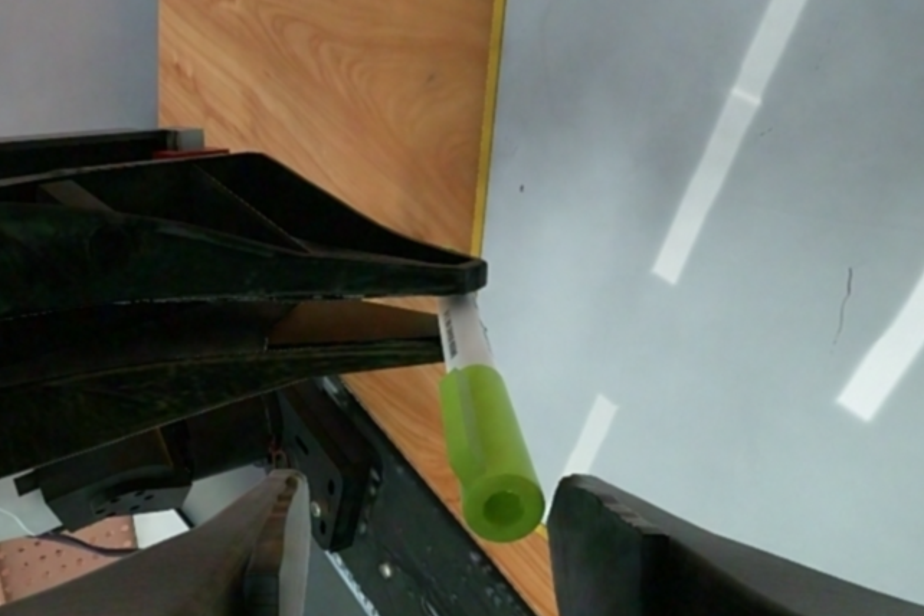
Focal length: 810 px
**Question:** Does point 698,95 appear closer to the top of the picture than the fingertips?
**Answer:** yes

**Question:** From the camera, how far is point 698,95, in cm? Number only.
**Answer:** 24.8

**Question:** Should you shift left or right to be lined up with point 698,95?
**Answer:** right

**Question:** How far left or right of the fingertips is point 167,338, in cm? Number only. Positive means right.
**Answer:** -6.1

